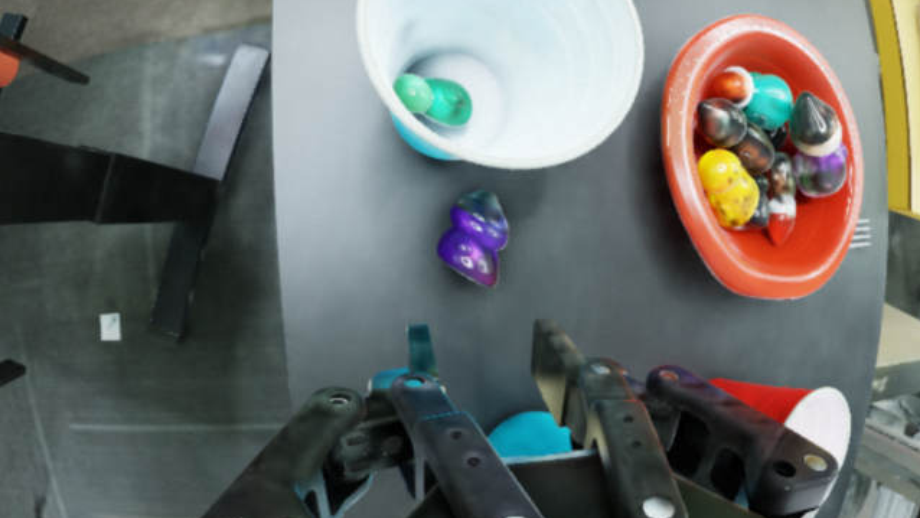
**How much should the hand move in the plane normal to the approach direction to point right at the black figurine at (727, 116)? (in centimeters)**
Right 15.5 cm; up 9.2 cm

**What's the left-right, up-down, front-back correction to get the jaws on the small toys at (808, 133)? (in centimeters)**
Right 21.1 cm; up 9.2 cm; forward 7.1 cm

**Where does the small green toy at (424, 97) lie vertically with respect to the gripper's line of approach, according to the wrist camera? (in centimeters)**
Up 8.7 cm

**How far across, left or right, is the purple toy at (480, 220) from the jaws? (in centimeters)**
Right 1.5 cm

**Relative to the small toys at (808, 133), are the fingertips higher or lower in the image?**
Lower

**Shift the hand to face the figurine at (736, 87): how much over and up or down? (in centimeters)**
Right 16.5 cm; up 11.1 cm

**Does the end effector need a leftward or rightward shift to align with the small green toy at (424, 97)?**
Left

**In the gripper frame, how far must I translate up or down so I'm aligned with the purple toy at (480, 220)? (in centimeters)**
Up 2.7 cm

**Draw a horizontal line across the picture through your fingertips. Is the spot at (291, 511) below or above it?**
Below

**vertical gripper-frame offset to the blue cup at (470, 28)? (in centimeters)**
Up 12.4 cm

